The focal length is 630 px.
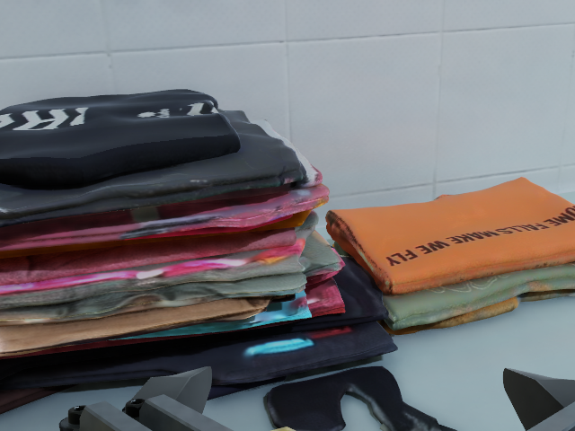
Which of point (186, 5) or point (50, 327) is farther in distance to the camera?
point (186, 5)

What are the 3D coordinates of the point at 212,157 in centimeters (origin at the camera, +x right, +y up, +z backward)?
(-5.5, 4.2, -45.9)

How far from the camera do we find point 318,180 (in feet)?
1.588

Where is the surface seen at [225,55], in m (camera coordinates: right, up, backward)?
(-0.069, 0.181, -0.707)

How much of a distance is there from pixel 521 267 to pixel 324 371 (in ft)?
0.713

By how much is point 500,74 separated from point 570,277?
320mm

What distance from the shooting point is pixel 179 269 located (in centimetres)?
47.1

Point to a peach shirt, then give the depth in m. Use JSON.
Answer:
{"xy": [57, 336], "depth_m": 0.433}

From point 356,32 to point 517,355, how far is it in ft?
1.349

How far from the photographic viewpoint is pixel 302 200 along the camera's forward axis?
46.8 centimetres

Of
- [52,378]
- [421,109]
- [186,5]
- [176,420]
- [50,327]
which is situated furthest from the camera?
[421,109]

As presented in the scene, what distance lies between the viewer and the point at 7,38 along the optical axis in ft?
2.107

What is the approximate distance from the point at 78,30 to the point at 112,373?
1.205ft

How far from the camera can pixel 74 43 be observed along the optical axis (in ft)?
2.168

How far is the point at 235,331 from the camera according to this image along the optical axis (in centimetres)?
51.2

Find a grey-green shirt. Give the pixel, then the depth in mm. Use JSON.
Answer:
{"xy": [316, 248], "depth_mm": 519}

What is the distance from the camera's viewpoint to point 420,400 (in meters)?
0.478

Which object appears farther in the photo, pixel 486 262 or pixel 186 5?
pixel 186 5

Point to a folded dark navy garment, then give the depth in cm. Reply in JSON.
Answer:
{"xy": [296, 357], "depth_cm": 49.3}

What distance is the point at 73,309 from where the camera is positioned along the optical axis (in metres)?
0.442
